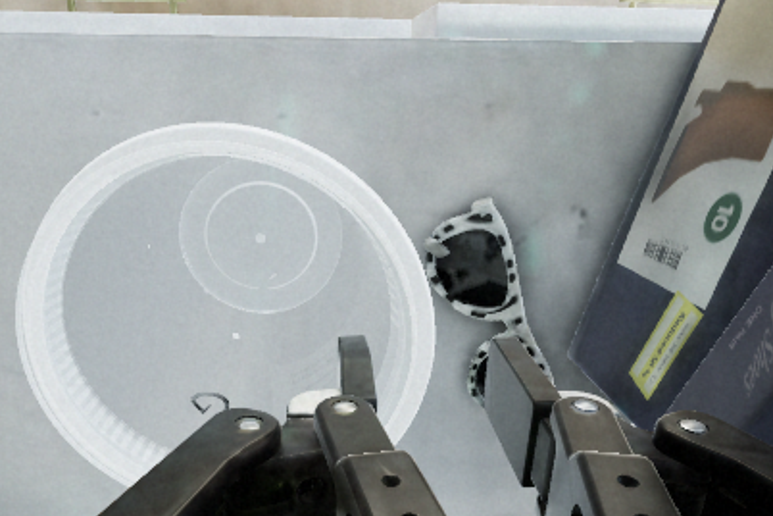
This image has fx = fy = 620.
jaw tip to the plastic container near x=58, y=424 distance: 113 mm
the sunglasses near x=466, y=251 forward separation from the jaw tips along the gripper's pointing direction: 142 mm
the sunglasses left/right from fingers: right by 41 mm
